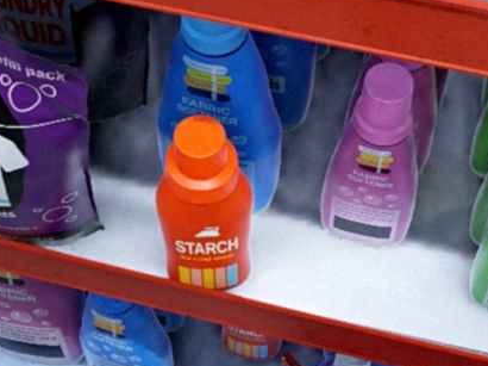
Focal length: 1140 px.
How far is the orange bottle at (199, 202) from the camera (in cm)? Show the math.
True span: about 5.8 cm
Edges: (154, 201), (252, 204)
Span in the image = sqrt((252 - 154)^2 + (204 - 201)^2) = 98 px
Distance from the camera = focal length * true span / span in the image = 1140 * 5.8 / 98 = 67.5 cm
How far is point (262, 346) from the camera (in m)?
1.061
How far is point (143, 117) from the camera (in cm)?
83.5
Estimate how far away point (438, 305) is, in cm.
77.2
